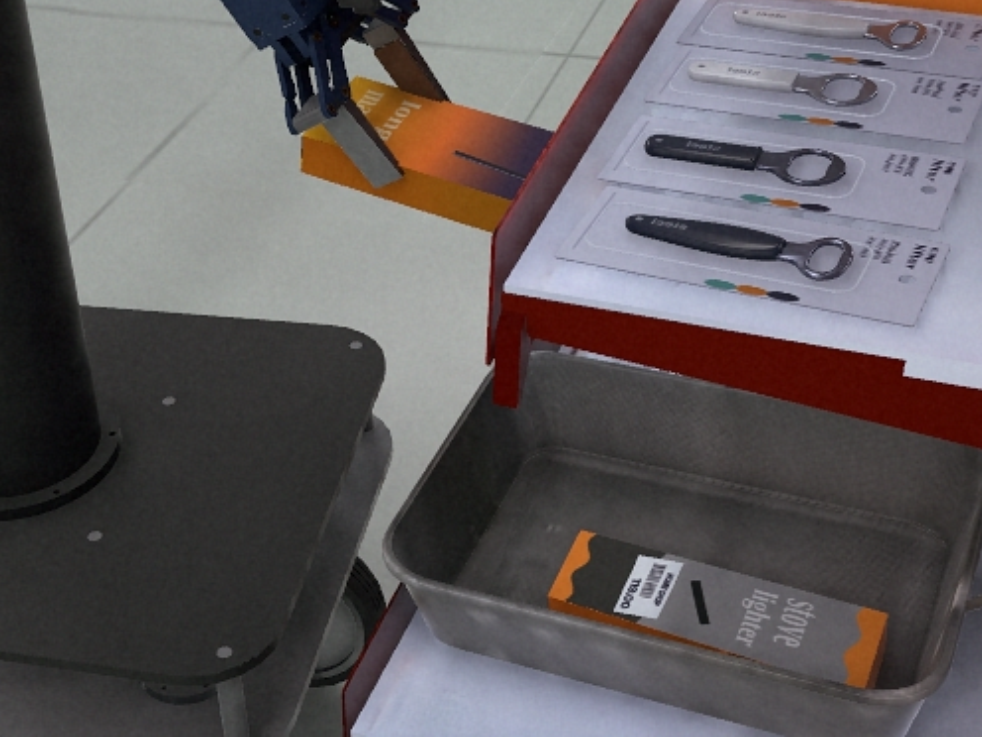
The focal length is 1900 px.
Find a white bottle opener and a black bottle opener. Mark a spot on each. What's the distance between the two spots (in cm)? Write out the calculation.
White bottle opener: at (937, 52), depth ~ 100.8 cm
Black bottle opener: at (759, 181), depth ~ 91.3 cm
Difference in the image plane ~ 13.9 cm
Depth difference = 100.8 - 91.3 = 9.5 cm
Straight-line distance = sqrt(difference in the image plane**2 + depth difference**2) = sqrt(13.9**2 + 9.5**2) = 16.8 cm
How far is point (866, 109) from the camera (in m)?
0.962
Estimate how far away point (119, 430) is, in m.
1.722
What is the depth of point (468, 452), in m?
1.186
